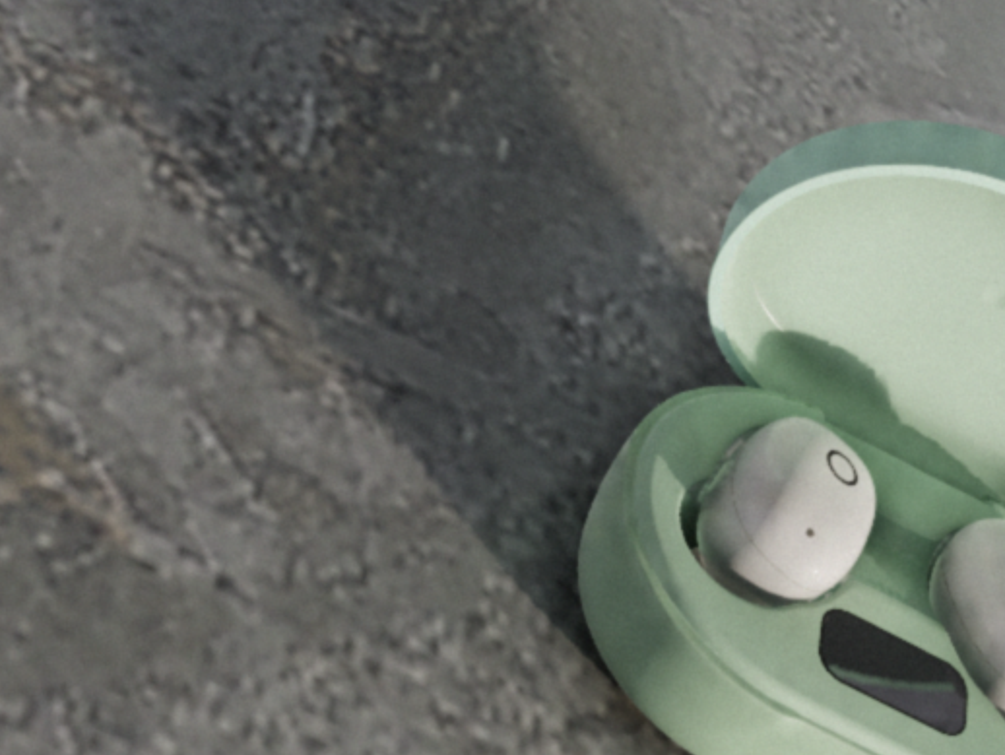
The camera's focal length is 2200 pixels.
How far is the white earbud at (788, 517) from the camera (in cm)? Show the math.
True span: about 1.6 cm
Edge pixels: (723, 465), (851, 568)
Span in the image = sqrt((851 - 723)^2 + (568 - 465)^2) = 164 px
Depth = focal length * true span / span in the image = 2200 * 1.6 / 164 = 21.5 cm
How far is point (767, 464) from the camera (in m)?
0.21
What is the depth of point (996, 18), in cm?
32.9
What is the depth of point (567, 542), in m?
0.23
